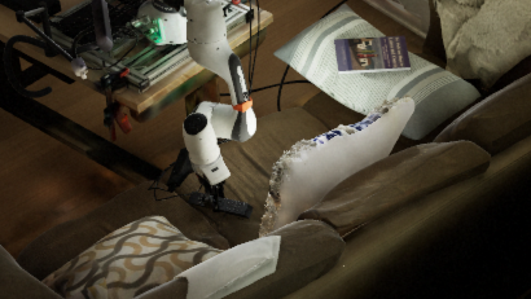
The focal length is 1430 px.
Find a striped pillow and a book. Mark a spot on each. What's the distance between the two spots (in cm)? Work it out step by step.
Striped pillow: pixel (361, 93), depth ≈ 451.2 cm
Book: pixel (376, 61), depth ≈ 452.4 cm
Offset across the image ≈ 11.2 cm
Depth offset = 452.4 - 451.2 = 1.2 cm
Distance = √(offset across the image² + depth offset²) = √(11.2² + 1.2²) = 11.3 cm
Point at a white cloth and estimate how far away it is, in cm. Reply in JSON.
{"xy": [238, 262], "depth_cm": 348.0}
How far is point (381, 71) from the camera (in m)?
4.507
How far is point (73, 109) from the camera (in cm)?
538.0
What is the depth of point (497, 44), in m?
4.550
